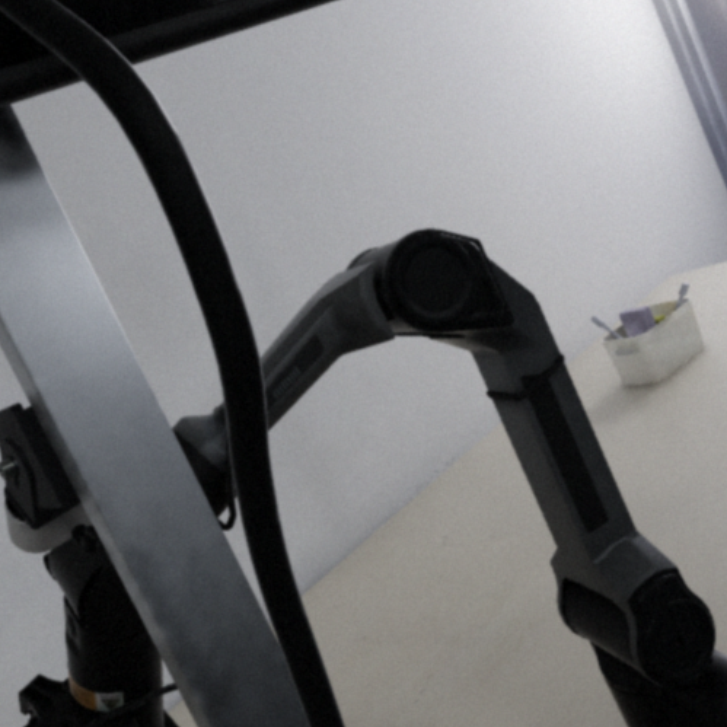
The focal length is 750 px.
the black cable at (246, 421) camera depth (feet):
0.6
the black cable at (246, 421) / the point at (547, 93) distance (feet):
6.6
the caddy at (679, 329) camera range (feet):
5.0
